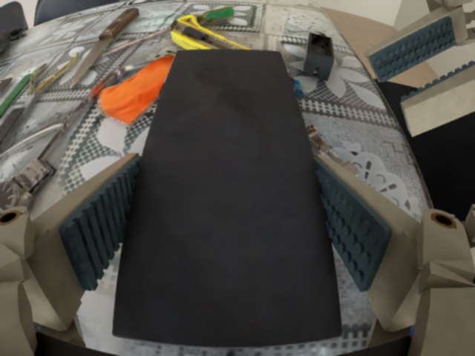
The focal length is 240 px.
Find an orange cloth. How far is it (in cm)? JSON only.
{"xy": [116, 104], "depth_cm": 16.8}
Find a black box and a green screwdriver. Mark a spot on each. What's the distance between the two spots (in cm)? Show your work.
Black box: at (231, 240), depth ≈ 7.1 cm
Green screwdriver: at (214, 14), depth ≈ 25.5 cm
Offset in the image plane ≈ 22.3 cm
Depth offset = 25.5 - 7.1 = 18.4 cm
Total distance = √(offset in the image plane² + depth offset²) = √(22.3² + 18.4²) = 28.9 cm
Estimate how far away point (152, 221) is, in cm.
7.3
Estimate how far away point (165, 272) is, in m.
0.064
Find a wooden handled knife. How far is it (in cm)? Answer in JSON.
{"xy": [116, 27], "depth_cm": 24.1}
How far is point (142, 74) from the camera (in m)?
0.164
